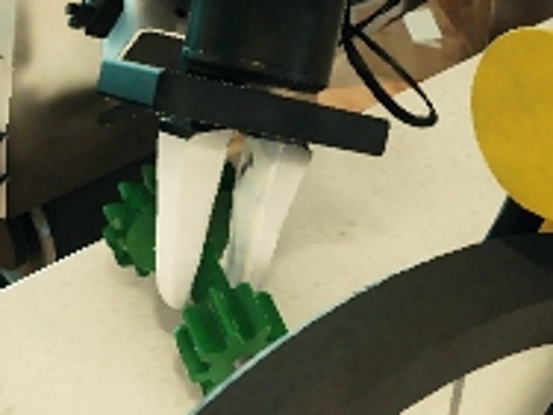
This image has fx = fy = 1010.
Operator: How distant is the surface at (510, 269) from the surface at (322, 66)? (in cm)
Robot: Approximately 22.2 cm
Operator: how far between the surface at (60, 198) and the surface at (466, 207)
(in cm)
Robot: Approximately 29.6 cm
Operator: Which object, the surface at (510, 269) or the surface at (466, 207), has more distance to the camera?
Robot: The surface at (466, 207)
Operator: What is the distance between the camera and the surface at (322, 66)? (in cm)
Robot: Approximately 38.2 cm
Operator: From this vantage point, how far off is the surface at (92, 363)? (in cm)
Robot: Approximately 41.1 cm
Operator: How far is it from the surface at (327, 128) over to the surface at (92, 363)? (in cm)
Robot: Approximately 13.6 cm
